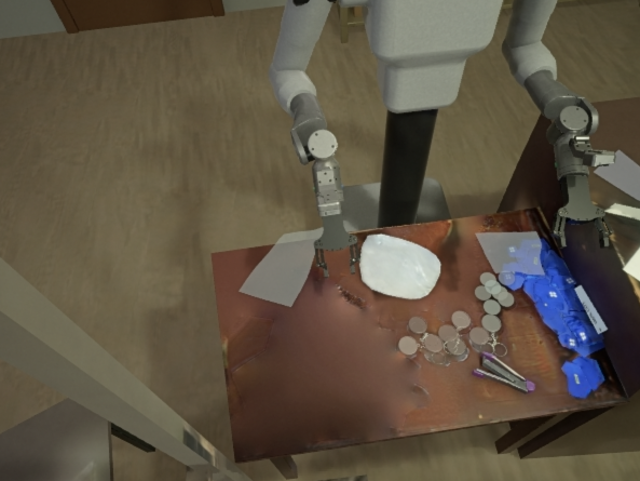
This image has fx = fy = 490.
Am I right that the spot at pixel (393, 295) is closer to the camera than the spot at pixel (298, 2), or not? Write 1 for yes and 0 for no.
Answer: 0
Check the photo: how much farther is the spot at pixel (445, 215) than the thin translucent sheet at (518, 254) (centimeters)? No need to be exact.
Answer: 67 cm
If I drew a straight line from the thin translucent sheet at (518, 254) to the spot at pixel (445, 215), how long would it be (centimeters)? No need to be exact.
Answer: 68 cm
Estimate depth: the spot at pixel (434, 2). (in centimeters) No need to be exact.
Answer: 92 cm
